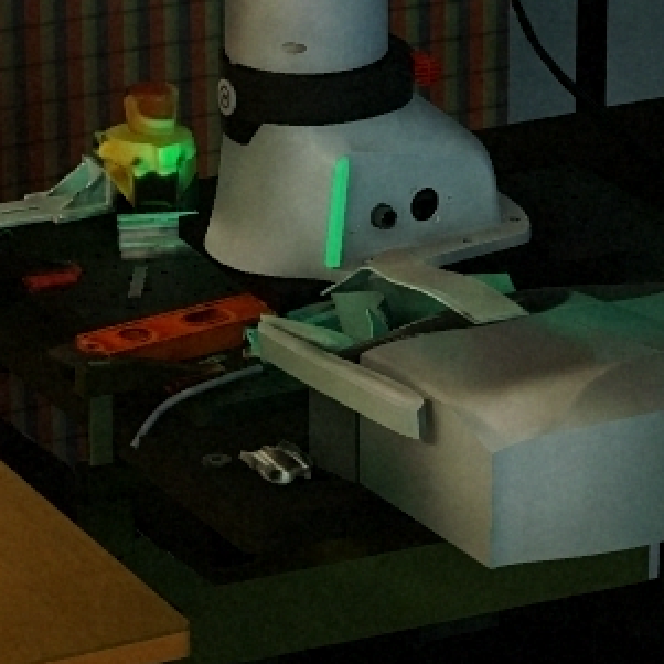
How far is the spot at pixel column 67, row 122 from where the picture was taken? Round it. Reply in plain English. The spot at pixel column 67, row 122 lies at roughly 14 ft from the camera.
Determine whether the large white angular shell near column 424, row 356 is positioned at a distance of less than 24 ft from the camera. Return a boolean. True
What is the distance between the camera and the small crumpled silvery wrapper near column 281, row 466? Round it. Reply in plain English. Along the camera's viewing axis, the small crumpled silvery wrapper near column 281, row 466 is 10 ft out.
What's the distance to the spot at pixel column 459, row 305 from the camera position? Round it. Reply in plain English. Measured from the camera, the spot at pixel column 459, row 305 is 10 ft away.
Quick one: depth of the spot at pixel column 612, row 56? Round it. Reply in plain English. The camera is separated from the spot at pixel column 612, row 56 by 16 ft.
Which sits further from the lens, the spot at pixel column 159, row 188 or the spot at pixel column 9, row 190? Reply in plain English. As for the spot at pixel column 9, row 190 and the spot at pixel column 159, row 188, the farther away is the spot at pixel column 9, row 190.
